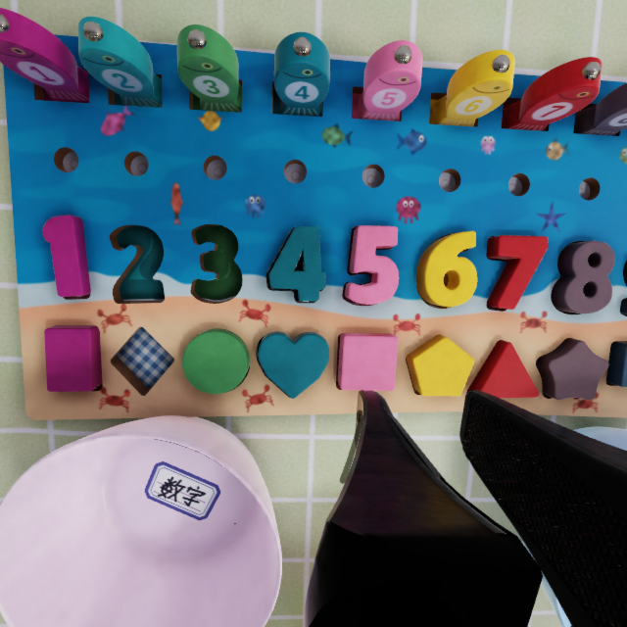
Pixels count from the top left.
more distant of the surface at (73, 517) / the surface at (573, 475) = the surface at (73, 517)
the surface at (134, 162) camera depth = 153 mm
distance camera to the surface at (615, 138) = 157 mm
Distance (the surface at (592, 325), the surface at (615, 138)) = 97 mm
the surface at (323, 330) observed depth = 161 mm
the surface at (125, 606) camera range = 155 mm
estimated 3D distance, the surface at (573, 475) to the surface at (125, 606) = 209 mm
